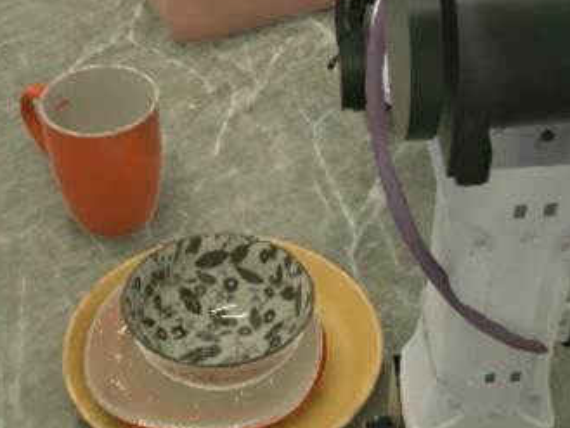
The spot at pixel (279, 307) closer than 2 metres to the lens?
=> Yep.
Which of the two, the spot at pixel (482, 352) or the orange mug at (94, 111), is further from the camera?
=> The orange mug at (94, 111).
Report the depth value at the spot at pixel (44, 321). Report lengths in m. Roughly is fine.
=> Roughly 0.87 metres.
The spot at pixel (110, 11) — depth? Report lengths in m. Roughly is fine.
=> Roughly 1.16 metres.
